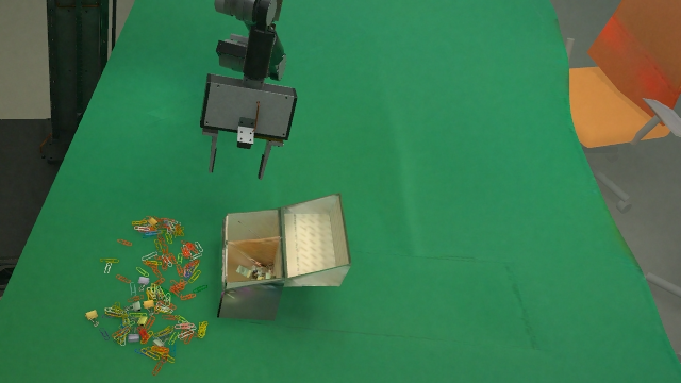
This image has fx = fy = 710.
Depth estimate for the spot at x=35, y=157, please. (in feet) Round it. Format: JSON

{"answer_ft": 6}

So how far away from us is the spot at x=65, y=147 in this picture (feet)? Round it. Format: JSON

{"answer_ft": 6}

What's the 3D distance the spot at x=61, y=127 to the spot at x=336, y=244 (feet)? Round it. Format: JSON

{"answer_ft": 3}

Figure out the depth difference between the spot at x=92, y=83 and the closer spot at x=336, y=244
(in feet) Round it. Format: JSON

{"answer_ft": 2}

Report the depth value at the spot at x=294, y=280. (in feet) Round it. Format: JSON

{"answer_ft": 4}

Let me check the distance from the spot at x=294, y=280 to the spot at x=35, y=157. (in feet) Round it. Format: JSON

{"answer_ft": 4}

Along the viewing direction, how far away is the spot at x=18, y=144 (feet)? Round it. Format: JSON

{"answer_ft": 6}

